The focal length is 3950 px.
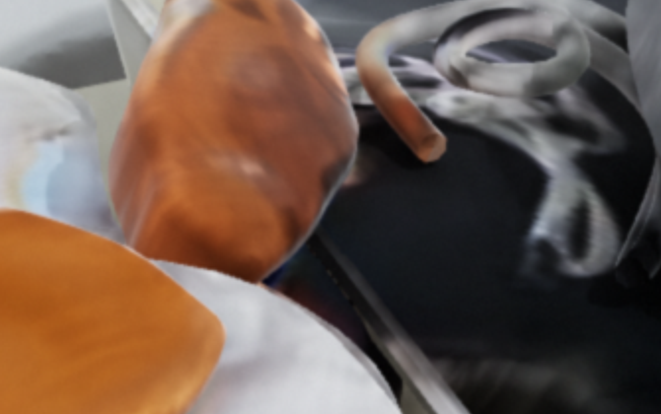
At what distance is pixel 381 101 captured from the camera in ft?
1.961

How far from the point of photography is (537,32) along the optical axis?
1.982 ft

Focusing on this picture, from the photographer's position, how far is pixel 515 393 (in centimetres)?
55.0

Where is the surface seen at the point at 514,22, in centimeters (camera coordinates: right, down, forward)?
(2.8, -2.8, 60.6)

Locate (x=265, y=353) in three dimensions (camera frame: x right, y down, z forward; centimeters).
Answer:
(-0.9, 1.9, 51.7)

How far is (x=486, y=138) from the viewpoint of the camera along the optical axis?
600 mm

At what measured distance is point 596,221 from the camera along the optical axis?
57.8 centimetres

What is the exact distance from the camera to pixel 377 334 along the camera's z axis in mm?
549

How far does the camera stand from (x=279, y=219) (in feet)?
1.821

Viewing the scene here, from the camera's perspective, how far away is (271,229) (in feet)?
1.814

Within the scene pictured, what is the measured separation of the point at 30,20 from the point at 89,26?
0.49 inches
